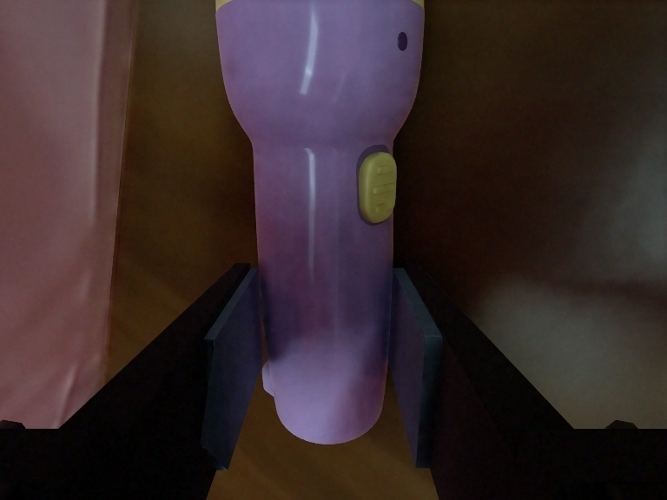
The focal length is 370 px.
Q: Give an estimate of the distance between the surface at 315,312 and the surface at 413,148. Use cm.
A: 5.9
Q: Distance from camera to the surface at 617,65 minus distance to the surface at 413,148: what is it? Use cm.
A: -2.6
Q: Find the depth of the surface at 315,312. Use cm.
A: 8.7
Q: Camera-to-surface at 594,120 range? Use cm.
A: 9.0
